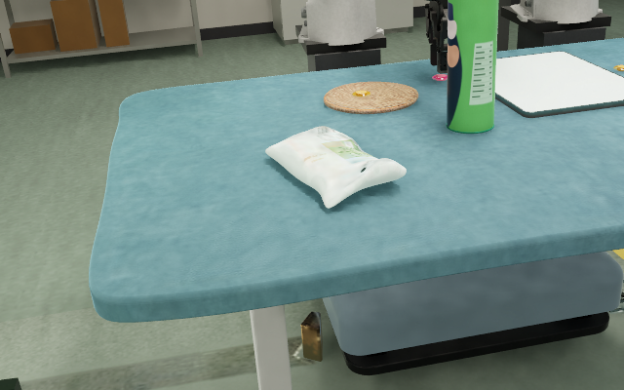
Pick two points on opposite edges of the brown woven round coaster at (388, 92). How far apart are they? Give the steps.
Actual span ~ 15.6 cm
Opposite edges: (323, 97), (418, 97)
Span in pixels = 418 - 323 = 95 px
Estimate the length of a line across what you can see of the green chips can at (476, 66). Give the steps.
Actual span ~ 6.6 cm
Opposite edges: (447, 66), (496, 67)
Span in pixels = sqrt((496 - 447)**2 + (67 - 66)**2) = 49 px
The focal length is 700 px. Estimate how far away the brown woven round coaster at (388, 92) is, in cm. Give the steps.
Depth = focal length * actual span / span in pixels = 700 * 15.6 / 95 = 114.9 cm
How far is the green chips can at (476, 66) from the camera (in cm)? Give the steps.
Depth = focal length * actual span / span in pixels = 700 * 6.6 / 49 = 94.3 cm
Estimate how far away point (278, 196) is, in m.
0.851
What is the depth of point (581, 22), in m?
1.522
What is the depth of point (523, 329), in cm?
165.2
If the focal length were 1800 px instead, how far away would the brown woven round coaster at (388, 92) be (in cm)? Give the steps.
Depth = focal length * actual span / span in pixels = 1800 * 15.6 / 95 = 295.6 cm
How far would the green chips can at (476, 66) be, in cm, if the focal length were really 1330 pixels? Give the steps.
Depth = focal length * actual span / span in pixels = 1330 * 6.6 / 49 = 179.1 cm
